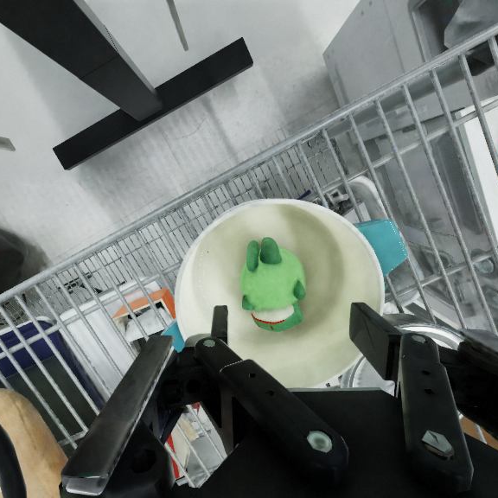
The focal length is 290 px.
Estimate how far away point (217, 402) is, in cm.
11.5
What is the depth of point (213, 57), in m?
0.757
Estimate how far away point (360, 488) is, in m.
0.061
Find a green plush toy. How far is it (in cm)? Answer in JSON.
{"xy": [278, 274], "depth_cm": 19.1}
